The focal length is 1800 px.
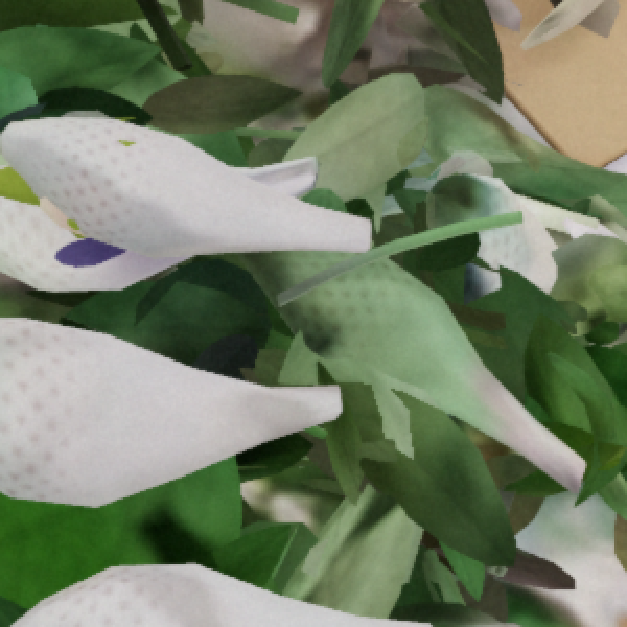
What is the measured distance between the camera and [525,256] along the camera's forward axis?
475 mm

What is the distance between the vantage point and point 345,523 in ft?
1.367

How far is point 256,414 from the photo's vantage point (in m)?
0.359

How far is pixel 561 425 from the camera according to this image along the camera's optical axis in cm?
46.5

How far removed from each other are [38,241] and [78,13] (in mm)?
71

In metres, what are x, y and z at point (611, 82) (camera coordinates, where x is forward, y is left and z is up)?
(0.555, -0.092, 0.071)

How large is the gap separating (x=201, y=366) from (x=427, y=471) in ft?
0.197

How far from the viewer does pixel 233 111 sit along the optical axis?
43.1cm

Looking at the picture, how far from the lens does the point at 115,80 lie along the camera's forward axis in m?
0.443

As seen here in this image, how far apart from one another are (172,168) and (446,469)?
105 mm

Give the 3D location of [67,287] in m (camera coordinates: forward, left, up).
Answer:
(0.424, 0.058, 0.006)

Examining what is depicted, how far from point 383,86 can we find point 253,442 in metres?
0.136

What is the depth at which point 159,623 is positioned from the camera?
0.320 metres

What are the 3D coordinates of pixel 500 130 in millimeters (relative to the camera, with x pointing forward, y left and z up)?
(531, -55, 54)

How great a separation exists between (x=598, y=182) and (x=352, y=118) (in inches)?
3.91

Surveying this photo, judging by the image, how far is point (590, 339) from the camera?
491mm

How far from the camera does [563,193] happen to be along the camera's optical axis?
1.722ft
